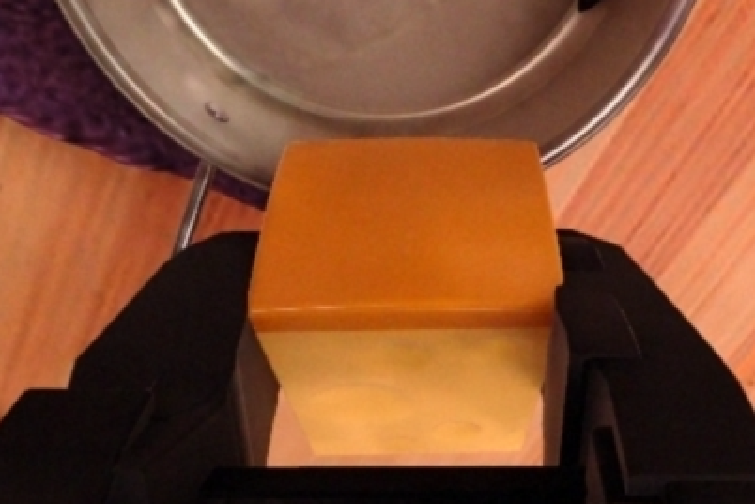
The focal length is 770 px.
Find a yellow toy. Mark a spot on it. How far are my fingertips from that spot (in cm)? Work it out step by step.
Where the fingertips would meet: at (413, 300), depth: about 11.2 cm
Yellow toy: at (350, 262), depth: about 9.4 cm
Ahead = object depth - fingertip depth = 9.4 - 11.2 = -1.8 cm
Right of the fingertips: about -0.7 cm
Down from the fingertips: about -0.6 cm
Distance = sqrt(ahead^2 + right^2 + down^2) = sqrt((-1.8)^2 + (-0.7)^2 + (-0.6)^2) = 2.0 cm
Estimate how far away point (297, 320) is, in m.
0.092
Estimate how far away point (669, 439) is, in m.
0.068
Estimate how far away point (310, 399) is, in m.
0.116
